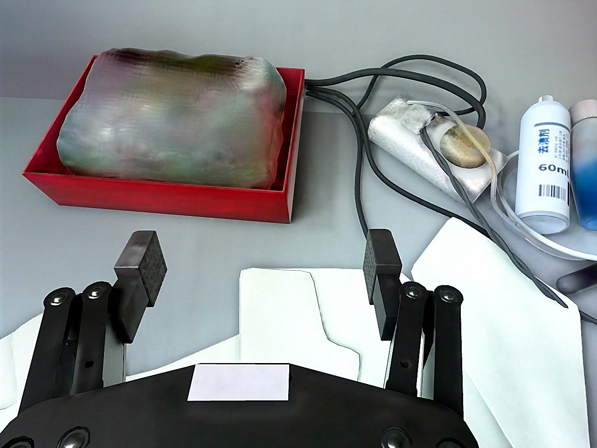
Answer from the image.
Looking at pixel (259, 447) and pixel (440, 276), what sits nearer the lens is pixel (259, 447).
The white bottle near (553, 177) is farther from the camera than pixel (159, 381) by 0.235 metres.
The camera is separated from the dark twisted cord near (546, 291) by 0.308 metres.
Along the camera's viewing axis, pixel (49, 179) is 0.311 metres out.
